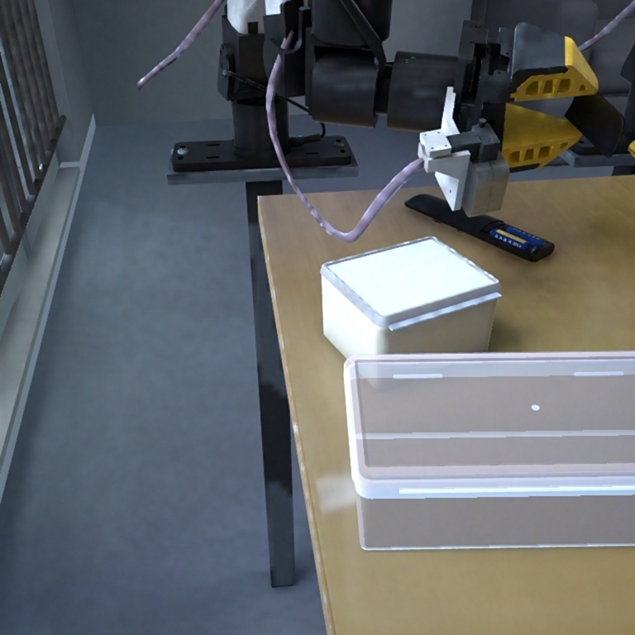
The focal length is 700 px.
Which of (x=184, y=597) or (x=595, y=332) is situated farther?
(x=184, y=597)

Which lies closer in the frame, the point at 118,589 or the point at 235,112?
the point at 235,112

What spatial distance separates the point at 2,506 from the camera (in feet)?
4.430

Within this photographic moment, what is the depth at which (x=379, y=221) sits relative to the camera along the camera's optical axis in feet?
2.190

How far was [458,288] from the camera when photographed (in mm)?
450

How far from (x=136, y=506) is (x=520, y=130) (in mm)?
1088

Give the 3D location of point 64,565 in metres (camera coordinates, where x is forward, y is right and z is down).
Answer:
(1.237, -0.448, 0.439)

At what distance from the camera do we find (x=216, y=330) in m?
1.855

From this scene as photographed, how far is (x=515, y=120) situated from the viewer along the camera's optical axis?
538 mm

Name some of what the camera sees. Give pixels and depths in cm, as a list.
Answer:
- clear plastic box (563,443): 33.1 cm

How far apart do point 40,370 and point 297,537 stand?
0.815 meters

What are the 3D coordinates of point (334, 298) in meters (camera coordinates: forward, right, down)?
(0.470, 0.011, -0.013)

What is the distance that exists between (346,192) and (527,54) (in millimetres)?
279

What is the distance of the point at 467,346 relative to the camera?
0.472m

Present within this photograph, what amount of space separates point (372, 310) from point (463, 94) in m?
0.179

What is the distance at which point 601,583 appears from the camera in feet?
1.092

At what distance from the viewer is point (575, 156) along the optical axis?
31.41 inches

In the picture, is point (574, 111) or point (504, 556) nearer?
point (504, 556)
